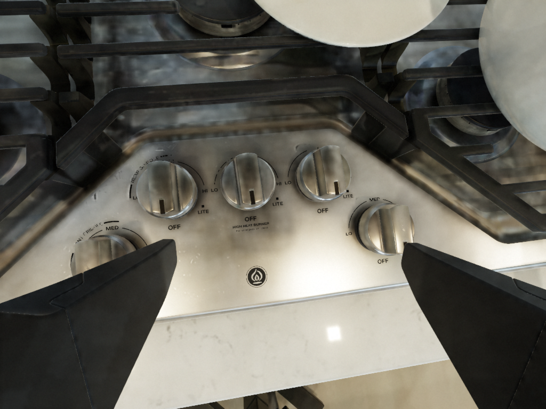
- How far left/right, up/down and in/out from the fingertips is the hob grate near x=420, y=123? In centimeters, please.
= right: 11.4 / up: 3.9 / forward: 14.1
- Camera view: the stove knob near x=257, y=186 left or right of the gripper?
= left
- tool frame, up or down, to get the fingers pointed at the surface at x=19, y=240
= down
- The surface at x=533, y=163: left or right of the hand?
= right
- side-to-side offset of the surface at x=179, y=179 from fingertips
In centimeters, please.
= left: 7.5
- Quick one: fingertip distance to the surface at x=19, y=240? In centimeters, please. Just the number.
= 26.0
